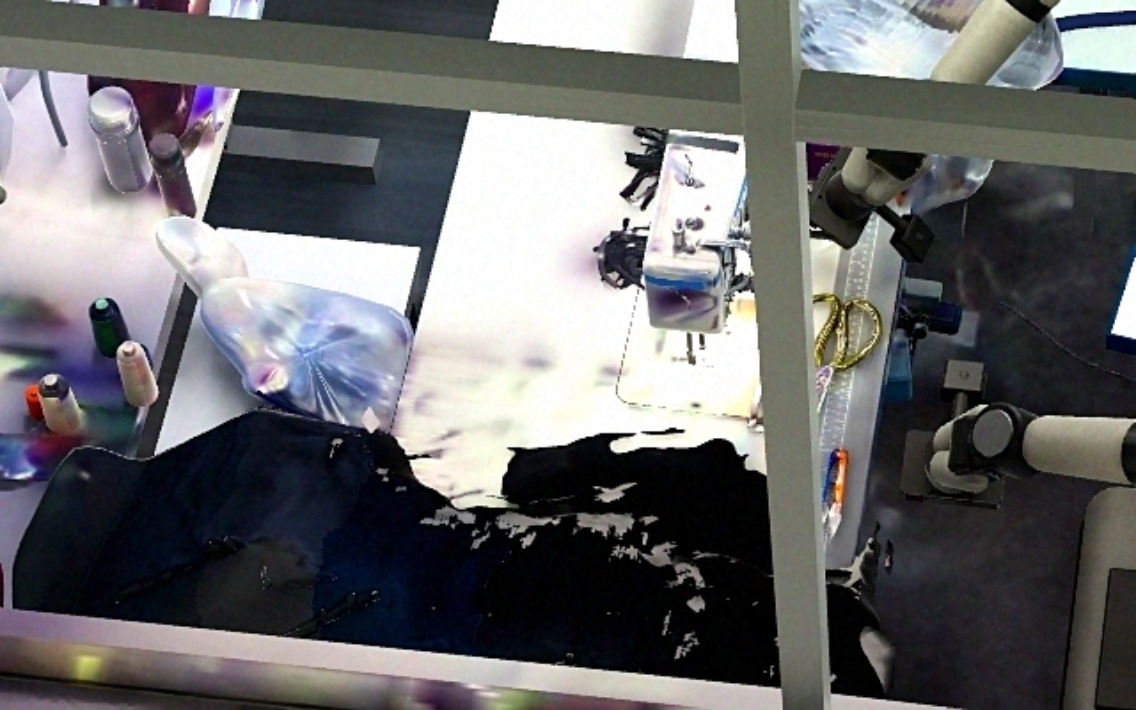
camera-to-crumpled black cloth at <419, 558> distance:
13.0 feet
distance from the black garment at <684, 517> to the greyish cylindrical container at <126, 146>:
2.6 feet
